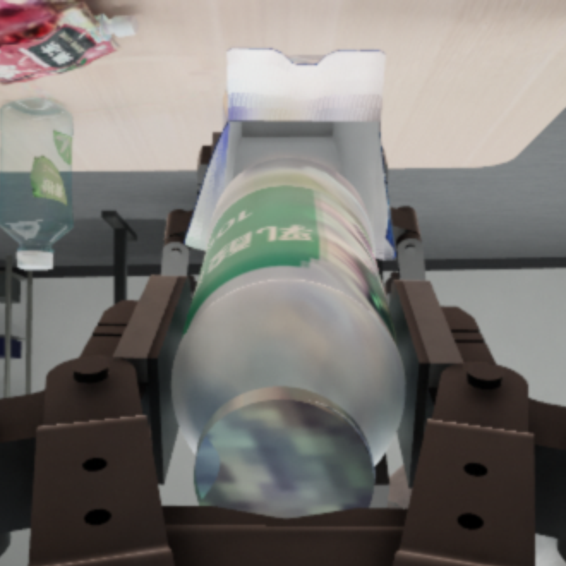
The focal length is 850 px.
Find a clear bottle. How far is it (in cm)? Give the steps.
Location: (33, 196)
Edge pixels: (35, 98), (35, 249)
Apparent size = 249 - 98 = 151 px
True size ≈ 14.2 cm
Distance = focal length · true size / apparent size = 850 · 14.2 / 151 = 79.9 cm
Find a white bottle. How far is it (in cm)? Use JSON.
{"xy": [282, 381], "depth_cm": 11.9}
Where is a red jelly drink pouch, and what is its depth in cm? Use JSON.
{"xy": [43, 26], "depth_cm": 59.3}
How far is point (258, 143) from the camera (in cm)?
47.9
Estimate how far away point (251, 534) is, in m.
0.09
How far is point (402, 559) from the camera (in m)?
0.07
